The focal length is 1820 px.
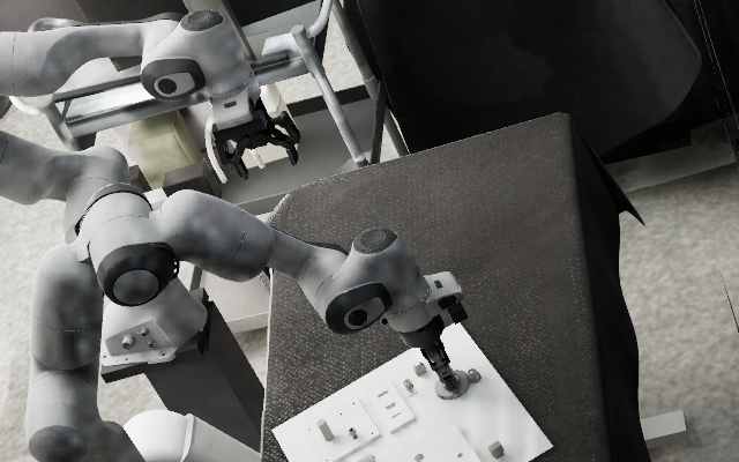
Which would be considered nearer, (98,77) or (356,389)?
(356,389)

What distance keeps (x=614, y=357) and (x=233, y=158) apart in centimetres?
76.0

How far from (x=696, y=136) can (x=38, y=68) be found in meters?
2.108

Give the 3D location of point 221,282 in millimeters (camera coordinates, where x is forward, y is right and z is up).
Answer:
(4744, -387, -134)

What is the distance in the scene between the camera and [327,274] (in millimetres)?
2939

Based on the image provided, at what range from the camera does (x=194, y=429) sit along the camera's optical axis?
10.904 ft

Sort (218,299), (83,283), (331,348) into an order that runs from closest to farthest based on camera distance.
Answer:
(83,283) → (331,348) → (218,299)

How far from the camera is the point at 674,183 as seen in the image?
14.928 ft

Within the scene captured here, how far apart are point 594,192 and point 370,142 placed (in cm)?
91.6

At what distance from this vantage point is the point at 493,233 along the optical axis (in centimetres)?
339.7

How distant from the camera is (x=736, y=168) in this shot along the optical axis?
14.792ft

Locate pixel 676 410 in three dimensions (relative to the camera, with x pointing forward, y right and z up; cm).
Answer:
(399.5, 67.3, -39.4)

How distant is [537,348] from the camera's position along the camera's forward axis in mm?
3133

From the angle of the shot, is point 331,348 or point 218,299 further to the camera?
point 218,299

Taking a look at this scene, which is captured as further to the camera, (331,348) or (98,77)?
(98,77)

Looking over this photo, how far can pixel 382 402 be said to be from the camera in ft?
10.336

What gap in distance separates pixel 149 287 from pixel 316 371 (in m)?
0.678

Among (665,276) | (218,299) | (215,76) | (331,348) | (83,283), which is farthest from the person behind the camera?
(218,299)

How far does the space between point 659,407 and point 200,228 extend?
64.01 inches

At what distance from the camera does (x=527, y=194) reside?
344.5 cm

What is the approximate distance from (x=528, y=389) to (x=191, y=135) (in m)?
1.608

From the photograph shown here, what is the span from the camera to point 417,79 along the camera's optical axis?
173.31 inches

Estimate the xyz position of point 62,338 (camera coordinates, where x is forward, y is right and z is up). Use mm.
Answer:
(2775, -467, -165)
